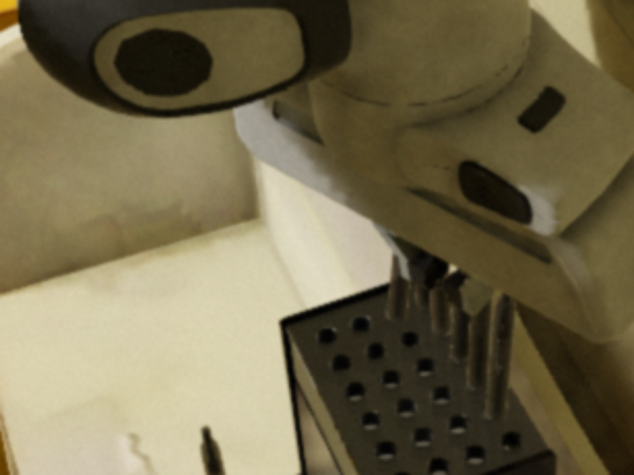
Query: How far does the spot at (x=279, y=160) lie from the point of view of this shot? Tell me briefly.
Result: The spot at (x=279, y=160) is at a depth of 75.5 centimeters.
Query: From the camera, how far is the spot at (x=424, y=209)? Tell me briefly.
Result: The camera is separated from the spot at (x=424, y=209) by 70.0 centimeters.
Query: how far away is the spot at (x=114, y=75) from the camera in this shot
Tell me briefly.
Result: The z-distance from the camera to the spot at (x=114, y=75) is 57.7 centimeters.
Query: Estimate the camera's range to the spot at (x=381, y=42). Tell me briefly.
Result: From where the picture was taken, the spot at (x=381, y=42) is about 59.6 centimeters away.
